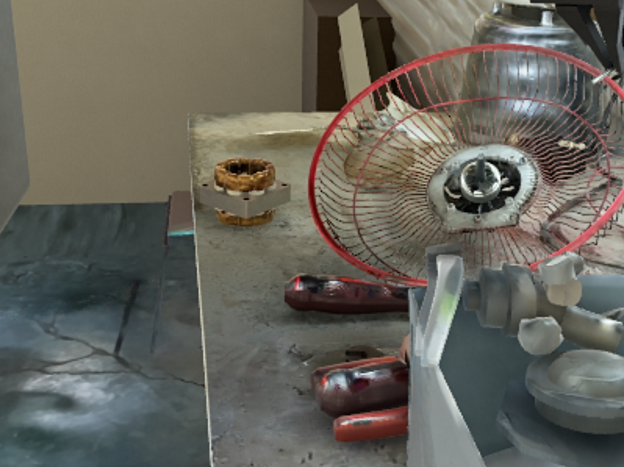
(1) Distance of the red handled pliers at (357,431) from the lens? No need to be exact. Write numbers in words.
Solution: sixty-three centimetres
(2) Of the copper coil motor stator at (251,180) and the spot at (601,369), which lies nearer to the camera?
Solution: the spot at (601,369)
(3) If you measured straight from the copper coil motor stator at (251,180) to the red handled pliers at (357,431) with a ruler, what would you get? No need to be exact. Write numbers in words.
Solution: thirty-five centimetres
(4) Less than 100 centimetres between the lens and the spot at (523,391)? True or false?
Solution: true
(5) What's the distance between the spot at (601,369) and the red wire fan guard at (476,202)? No need to be exact. Write numbers in words.
Solution: forty-three centimetres
